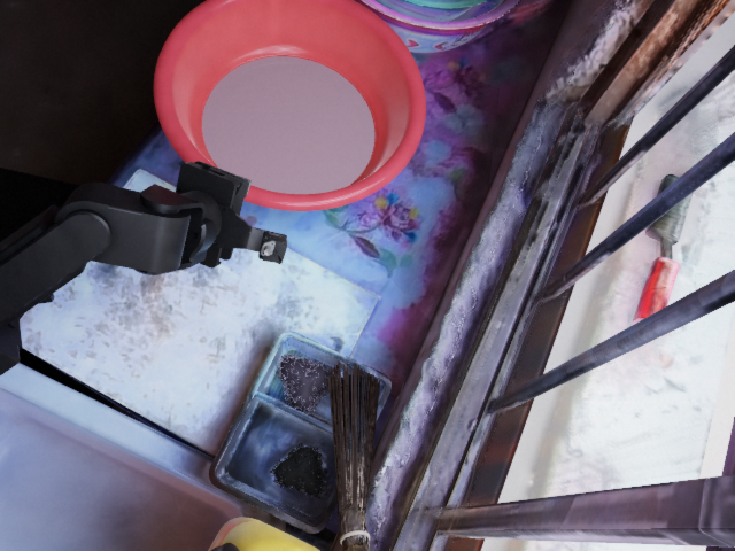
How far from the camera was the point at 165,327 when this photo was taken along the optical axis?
2.773 ft

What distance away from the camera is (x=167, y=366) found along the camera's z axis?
827 millimetres

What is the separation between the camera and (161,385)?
0.82m

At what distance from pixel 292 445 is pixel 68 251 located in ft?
1.25

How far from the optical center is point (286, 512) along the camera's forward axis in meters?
0.77

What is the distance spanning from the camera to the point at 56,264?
578mm

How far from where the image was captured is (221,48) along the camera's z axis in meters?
0.97

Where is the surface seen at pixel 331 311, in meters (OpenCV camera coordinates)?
(-0.050, 0.050, 0.893)

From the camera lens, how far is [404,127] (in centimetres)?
91.7

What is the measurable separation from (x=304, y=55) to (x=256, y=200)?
0.33 meters

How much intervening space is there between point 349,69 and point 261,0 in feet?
0.55

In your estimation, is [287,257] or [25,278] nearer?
[25,278]

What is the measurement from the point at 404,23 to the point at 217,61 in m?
0.29

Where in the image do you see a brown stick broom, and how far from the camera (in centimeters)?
(348, 454), 70.9 centimeters

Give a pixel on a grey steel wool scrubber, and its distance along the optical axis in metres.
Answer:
(303, 382), 0.820 metres

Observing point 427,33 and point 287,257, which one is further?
point 427,33

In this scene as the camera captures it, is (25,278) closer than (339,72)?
Yes

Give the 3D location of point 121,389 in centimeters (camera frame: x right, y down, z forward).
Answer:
(-30.8, 14.3, 80.7)

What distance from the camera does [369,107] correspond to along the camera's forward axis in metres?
1.02
